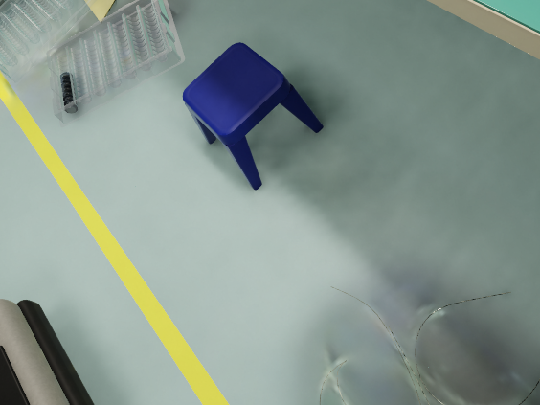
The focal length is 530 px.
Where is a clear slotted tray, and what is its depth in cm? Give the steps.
Position in the image: (99, 54)
Opposite edges: (51, 89), (174, 22)
Size in the image = √((174 - 51)² + (89 - 22)²) = 140 px
Actual size ≈ 43.2 cm
Depth = focal length · actual size / size in the image = 530 · 43.2 / 140 = 163.5 cm
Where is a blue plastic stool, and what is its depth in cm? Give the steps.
Position in the image: (255, 93)
Opposite edges: (219, 140), (286, 78)
Size in the image = √((286 - 219)² + (140 - 78)²) = 91 px
Actual size ≈ 19.1 cm
Depth = focal length · actual size / size in the image = 530 · 19.1 / 91 = 111.2 cm
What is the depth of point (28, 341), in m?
1.136
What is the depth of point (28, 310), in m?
1.248
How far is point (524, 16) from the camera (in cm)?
37.8
